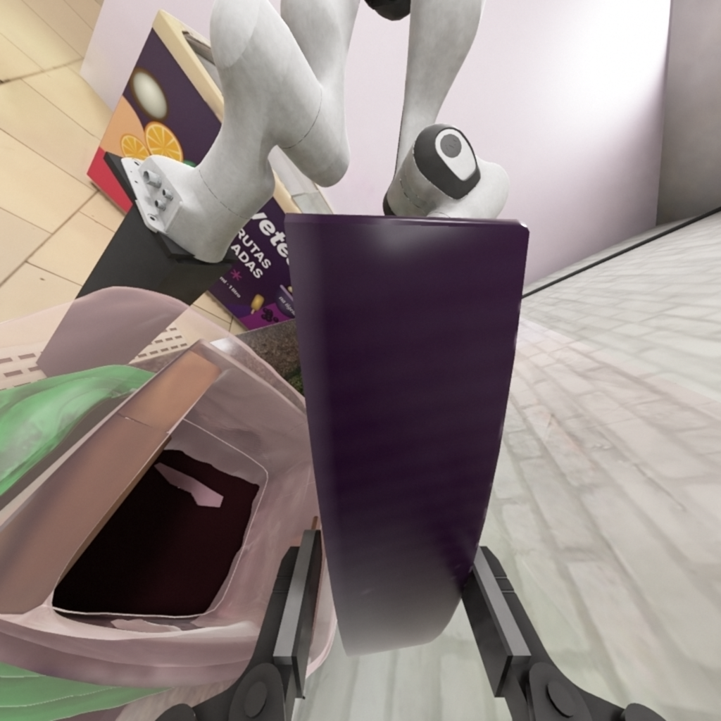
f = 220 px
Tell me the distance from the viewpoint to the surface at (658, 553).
approx. 26.4cm
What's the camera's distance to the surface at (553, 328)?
approx. 92.0cm
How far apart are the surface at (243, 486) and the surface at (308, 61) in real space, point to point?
approx. 69.6cm
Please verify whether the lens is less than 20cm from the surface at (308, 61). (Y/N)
N
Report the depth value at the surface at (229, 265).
approx. 59.2cm
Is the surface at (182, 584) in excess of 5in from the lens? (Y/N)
Y
